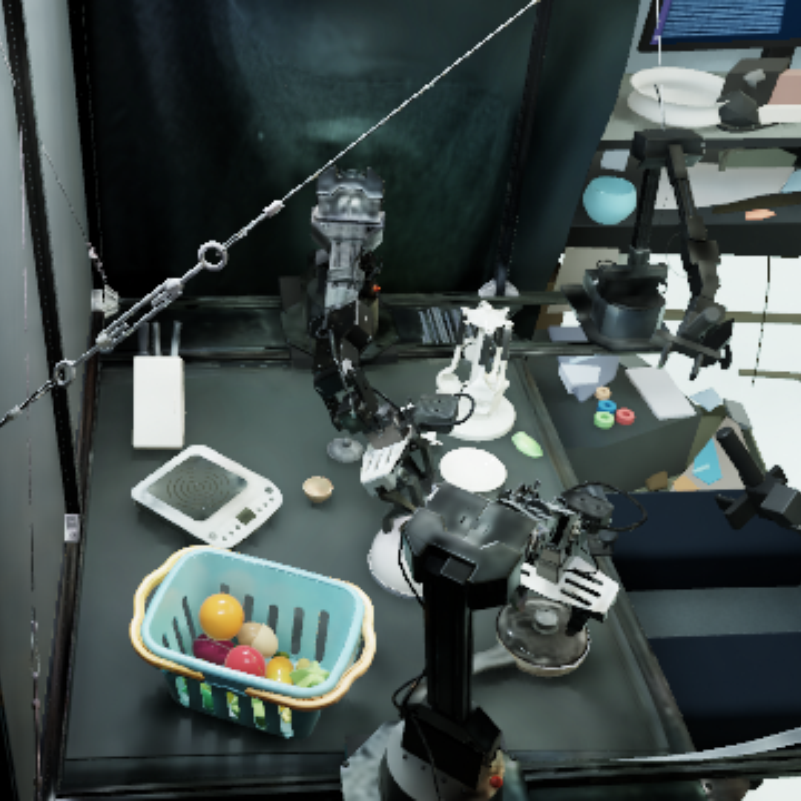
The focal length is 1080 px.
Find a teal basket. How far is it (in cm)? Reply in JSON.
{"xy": [345, 615], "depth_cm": 130.7}
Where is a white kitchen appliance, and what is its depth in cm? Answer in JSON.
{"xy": [176, 497], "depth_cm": 156.6}
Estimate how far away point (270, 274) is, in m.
2.09
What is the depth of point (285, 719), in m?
1.27
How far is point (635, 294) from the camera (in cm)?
191.1
